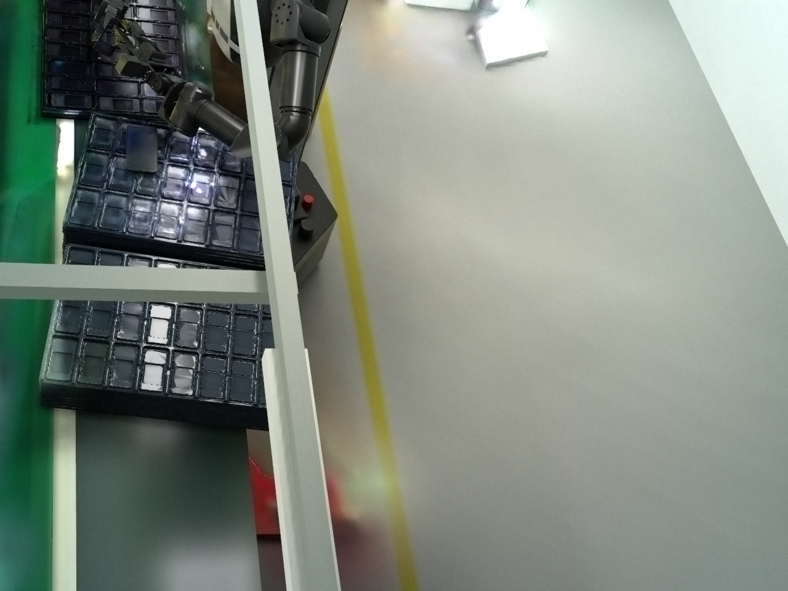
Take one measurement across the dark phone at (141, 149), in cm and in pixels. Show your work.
Physical span ≈ 7.8 cm
Edges: (126, 149), (157, 149)
Span in the image = 157 - 126 = 31 px
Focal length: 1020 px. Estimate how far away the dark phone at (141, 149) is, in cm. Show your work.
Depth = focal length · physical span / span in the image = 1020 · 7.8 / 31 = 256.6 cm
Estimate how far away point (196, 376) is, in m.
2.33
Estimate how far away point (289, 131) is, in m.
2.48
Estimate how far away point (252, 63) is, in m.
1.71
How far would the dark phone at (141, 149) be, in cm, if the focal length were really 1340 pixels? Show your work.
Depth = focal length · physical span / span in the image = 1340 · 7.8 / 31 = 337.2 cm
